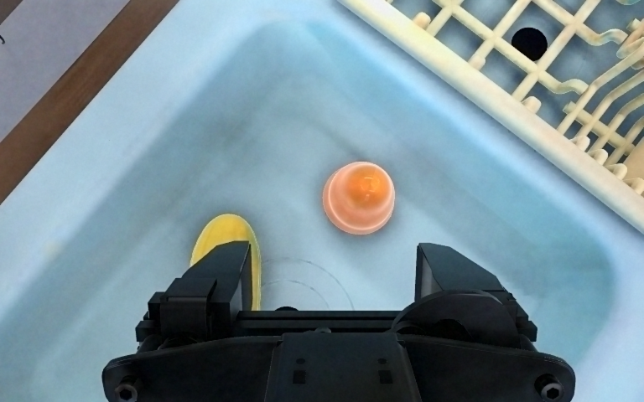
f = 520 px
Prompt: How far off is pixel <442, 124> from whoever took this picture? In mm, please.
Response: 194 mm

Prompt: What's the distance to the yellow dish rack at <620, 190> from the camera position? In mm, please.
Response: 177 mm

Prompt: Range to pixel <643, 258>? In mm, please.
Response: 183 mm

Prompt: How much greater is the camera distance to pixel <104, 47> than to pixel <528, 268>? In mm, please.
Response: 48 mm

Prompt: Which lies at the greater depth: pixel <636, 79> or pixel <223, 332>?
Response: pixel <636, 79>

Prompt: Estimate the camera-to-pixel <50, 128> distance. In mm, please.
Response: 281 mm

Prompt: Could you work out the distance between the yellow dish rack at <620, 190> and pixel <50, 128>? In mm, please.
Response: 270 mm

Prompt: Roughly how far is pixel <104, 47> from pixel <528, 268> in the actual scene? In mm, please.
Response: 247 mm

